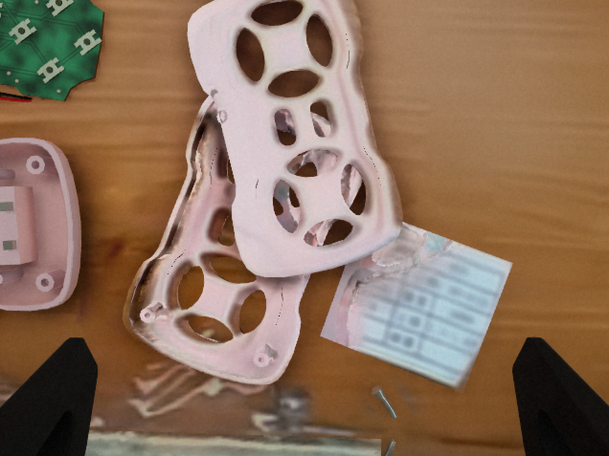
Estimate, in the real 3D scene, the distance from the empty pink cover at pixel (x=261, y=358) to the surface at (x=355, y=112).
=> 8.3 centimetres
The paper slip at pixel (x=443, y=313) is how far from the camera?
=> 17.7 centimetres
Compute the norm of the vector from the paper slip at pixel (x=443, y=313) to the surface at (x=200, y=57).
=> 11.1 centimetres
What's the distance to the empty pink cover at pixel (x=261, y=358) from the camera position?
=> 17.3 centimetres
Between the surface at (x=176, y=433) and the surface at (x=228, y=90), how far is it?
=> 11.6 centimetres
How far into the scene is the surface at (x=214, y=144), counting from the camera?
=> 17.5 centimetres
